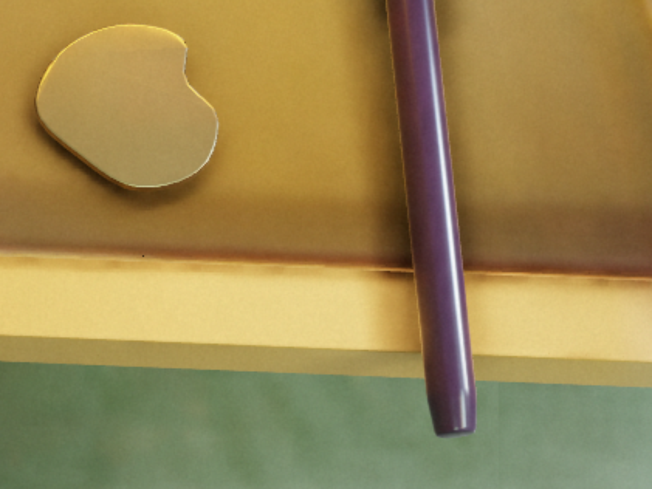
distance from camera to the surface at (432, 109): 0.40m.
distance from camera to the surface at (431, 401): 0.39m.
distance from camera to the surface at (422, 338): 0.40m.
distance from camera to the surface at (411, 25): 0.40m.
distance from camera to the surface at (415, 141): 0.40m.
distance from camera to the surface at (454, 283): 0.40m.
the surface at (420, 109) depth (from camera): 0.40m.
